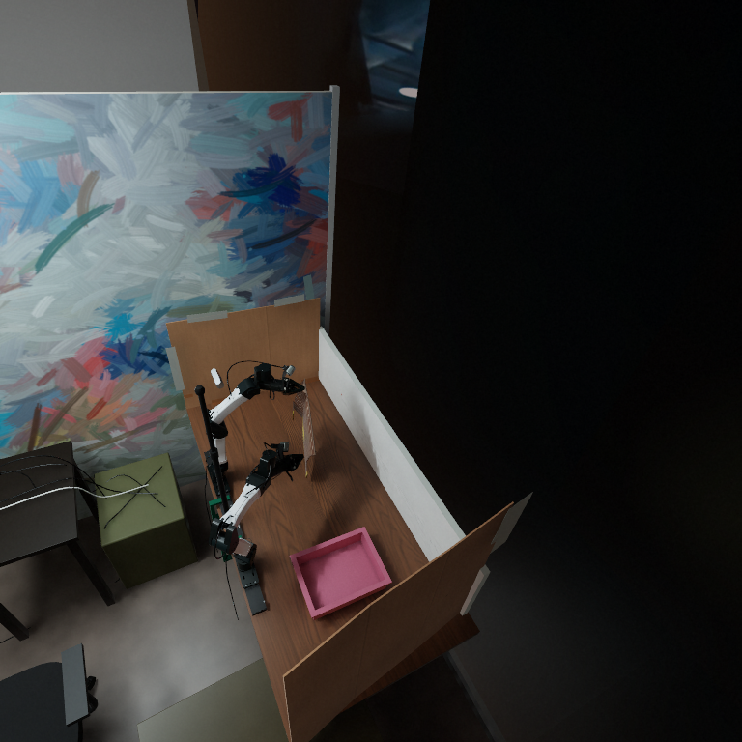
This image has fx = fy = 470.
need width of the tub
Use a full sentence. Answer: Width-wise, the tub comes in at 0.36 metres.
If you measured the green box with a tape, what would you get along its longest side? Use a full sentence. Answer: End to end, the green box spans about 0.68 metres.
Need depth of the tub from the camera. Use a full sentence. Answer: The tub is at a depth of 2.12 metres.
